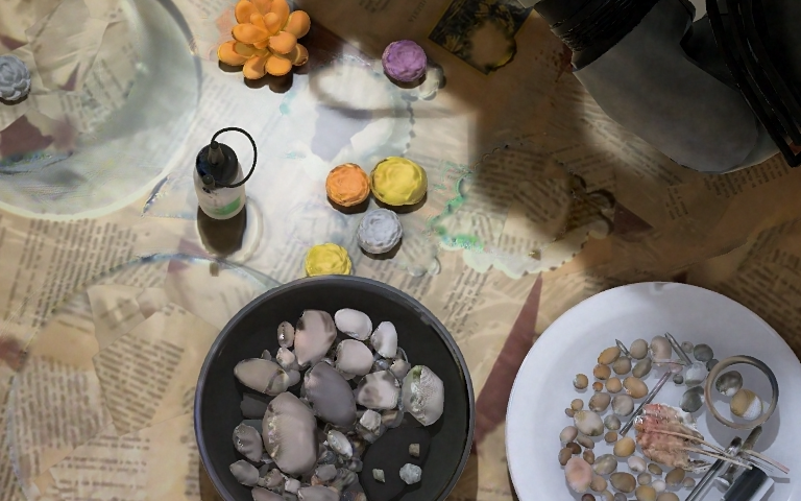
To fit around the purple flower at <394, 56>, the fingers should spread 3 cm.
